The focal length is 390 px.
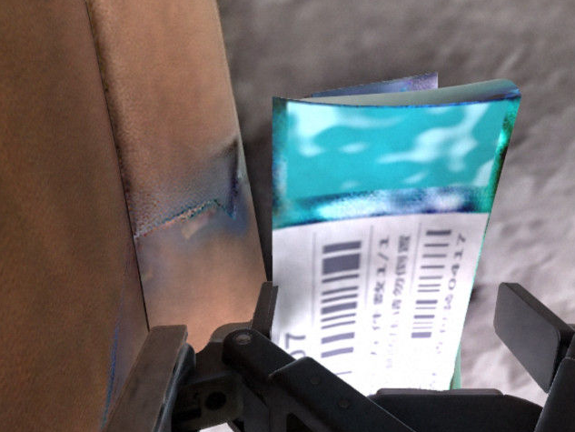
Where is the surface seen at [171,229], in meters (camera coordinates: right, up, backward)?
(-0.055, -0.006, -0.192)

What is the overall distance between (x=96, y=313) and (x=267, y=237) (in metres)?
0.124

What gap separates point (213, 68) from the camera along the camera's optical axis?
200 millimetres

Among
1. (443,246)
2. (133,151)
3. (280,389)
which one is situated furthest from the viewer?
(133,151)

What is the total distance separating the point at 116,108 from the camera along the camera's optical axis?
17.6 cm

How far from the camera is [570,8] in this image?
0.230 m

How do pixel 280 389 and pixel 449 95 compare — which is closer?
pixel 280 389

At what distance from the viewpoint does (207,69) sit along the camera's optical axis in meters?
0.196

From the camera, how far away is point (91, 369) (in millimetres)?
137

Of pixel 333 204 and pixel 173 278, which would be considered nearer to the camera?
pixel 333 204

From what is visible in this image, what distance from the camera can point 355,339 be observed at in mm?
166

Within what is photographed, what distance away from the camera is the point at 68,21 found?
13.3 centimetres

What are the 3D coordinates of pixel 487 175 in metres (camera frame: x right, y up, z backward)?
(0.075, 0.015, -0.143)

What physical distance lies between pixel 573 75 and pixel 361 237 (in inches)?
8.29

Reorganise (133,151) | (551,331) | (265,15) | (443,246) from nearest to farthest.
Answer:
(551,331)
(443,246)
(133,151)
(265,15)

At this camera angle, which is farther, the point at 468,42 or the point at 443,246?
the point at 468,42

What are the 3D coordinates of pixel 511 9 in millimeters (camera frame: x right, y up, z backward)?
(136, 125, -228)

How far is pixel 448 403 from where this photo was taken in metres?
0.087

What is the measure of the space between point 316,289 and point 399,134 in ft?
0.214

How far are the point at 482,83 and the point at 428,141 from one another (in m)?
0.043

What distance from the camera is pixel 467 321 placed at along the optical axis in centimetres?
28.2

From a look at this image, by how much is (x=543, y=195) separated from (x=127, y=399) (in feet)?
0.924

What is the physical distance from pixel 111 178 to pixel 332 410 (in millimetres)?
130
